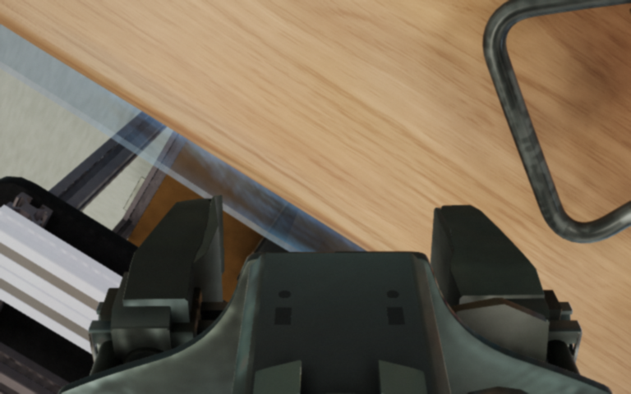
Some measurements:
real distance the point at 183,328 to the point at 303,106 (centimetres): 20
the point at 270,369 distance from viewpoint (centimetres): 10
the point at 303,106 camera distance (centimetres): 33
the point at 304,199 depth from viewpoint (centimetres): 35
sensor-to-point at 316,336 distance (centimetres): 11
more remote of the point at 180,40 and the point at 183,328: point at 180,40
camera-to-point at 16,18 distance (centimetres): 34
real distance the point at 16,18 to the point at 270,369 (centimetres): 29
